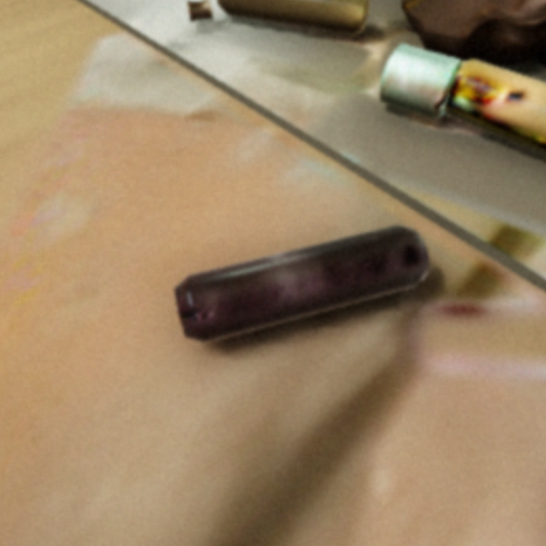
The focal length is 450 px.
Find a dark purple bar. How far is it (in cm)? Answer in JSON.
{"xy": [306, 281], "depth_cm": 7.5}
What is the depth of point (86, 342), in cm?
8.2
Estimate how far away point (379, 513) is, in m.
0.064
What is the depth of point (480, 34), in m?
0.127
